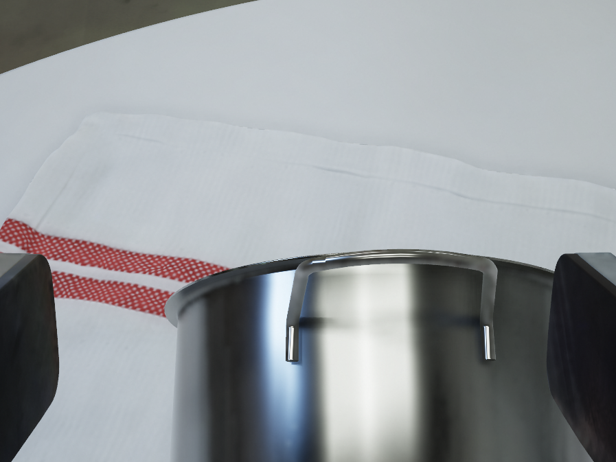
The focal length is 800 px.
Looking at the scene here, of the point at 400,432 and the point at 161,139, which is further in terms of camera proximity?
the point at 161,139

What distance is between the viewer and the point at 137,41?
0.349 m

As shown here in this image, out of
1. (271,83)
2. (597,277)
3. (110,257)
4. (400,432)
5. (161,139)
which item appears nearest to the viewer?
(597,277)

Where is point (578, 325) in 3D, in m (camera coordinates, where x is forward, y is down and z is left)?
(0.102, 0.012, -0.034)

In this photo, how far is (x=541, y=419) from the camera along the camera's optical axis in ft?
0.469

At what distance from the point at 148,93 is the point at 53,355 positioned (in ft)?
0.758

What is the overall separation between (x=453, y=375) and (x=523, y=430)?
0.016 metres

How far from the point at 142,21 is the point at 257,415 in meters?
1.438

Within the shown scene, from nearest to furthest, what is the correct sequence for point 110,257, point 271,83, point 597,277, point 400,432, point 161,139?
point 597,277 < point 400,432 < point 110,257 < point 161,139 < point 271,83

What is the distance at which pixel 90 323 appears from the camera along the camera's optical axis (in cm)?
26.2

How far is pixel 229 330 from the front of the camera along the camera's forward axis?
0.152 metres

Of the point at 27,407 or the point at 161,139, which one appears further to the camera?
the point at 161,139

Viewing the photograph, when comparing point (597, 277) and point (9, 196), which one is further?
point (9, 196)

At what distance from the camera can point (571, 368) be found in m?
0.104

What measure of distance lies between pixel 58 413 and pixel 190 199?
90mm

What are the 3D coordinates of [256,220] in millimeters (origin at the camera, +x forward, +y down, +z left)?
(287, -4, 18)

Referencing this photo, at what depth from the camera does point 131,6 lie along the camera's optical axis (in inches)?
59.48

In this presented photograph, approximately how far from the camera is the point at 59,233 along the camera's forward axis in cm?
28.4

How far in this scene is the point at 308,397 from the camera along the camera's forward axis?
138mm

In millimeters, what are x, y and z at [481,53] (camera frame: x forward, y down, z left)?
(339, -75, -73)

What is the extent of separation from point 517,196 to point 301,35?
0.123 meters

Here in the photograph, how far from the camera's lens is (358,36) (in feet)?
1.141

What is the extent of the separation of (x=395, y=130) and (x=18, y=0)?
4.618 feet
